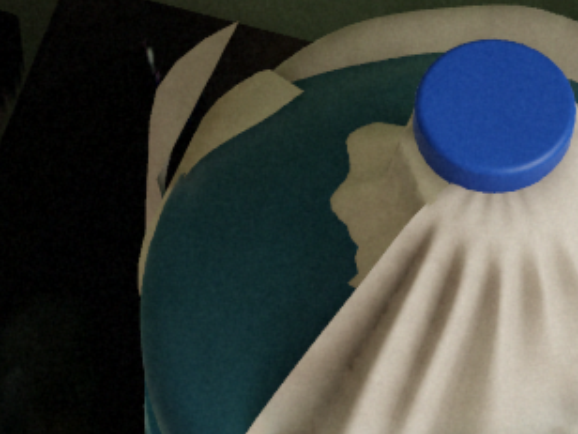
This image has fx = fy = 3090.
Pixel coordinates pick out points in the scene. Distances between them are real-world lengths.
A straight line from the point at <51, 423> to the point at <387, 423> would be 0.47 m long.
Of the pair the point at <387, 423> and the point at <107, 153>, the one farther out is the point at <107, 153>.
In camera coordinates, the point at <113, 40> has a depth of 1.71 m.
The direct distance between the point at <107, 153> and the point at <62, 194> works out to 0.04 m.
The point at <62, 194> has a depth from the camera of 1.66 m.
Depth-wise, of the point at <51, 423> and the point at <162, 185>, the nearer is the point at <162, 185>.
In camera coordinates, the point at <87, 342> has a depth of 1.61 m.
